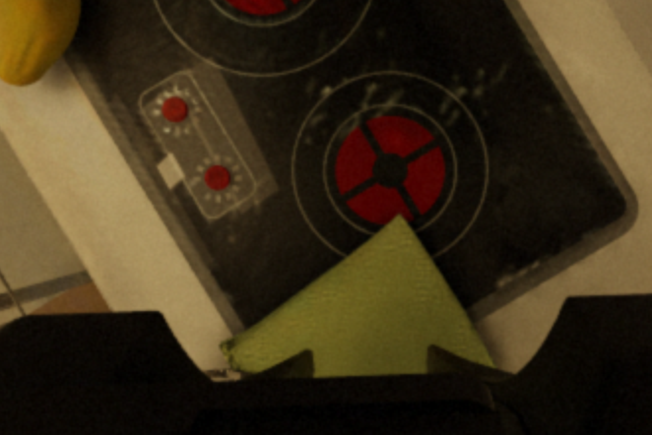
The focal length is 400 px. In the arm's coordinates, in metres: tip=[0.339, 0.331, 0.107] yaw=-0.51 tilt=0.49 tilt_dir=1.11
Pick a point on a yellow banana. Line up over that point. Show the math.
Yellow banana: at (34, 44)
Where the gripper would land: (371, 333)
Error right in the picture ≈ -0.138 m
Error up in the picture ≈ 0.132 m
Picture right, in the arm's axes = (cos(yaw), sin(yaw)) = (cos(-0.51), sin(-0.51)) = (0.873, -0.488)
Picture up, in the arm's axes = (-sin(yaw), cos(yaw)) = (0.488, 0.873)
Move = error right × picture right + error up × picture up = -0.138 × (0.873, -0.488) + 0.132 × (0.488, 0.873) = (-0.056, 0.183) m
Goal = tip + move = (0.339, 0.331) + (-0.056, 0.183) = (0.283, 0.514) m
Length of the move = √((-0.056)² + 0.183²) = 0.191 m
Lined up already (within 0.02 m)? 0.191 ≥ 0.02, so no
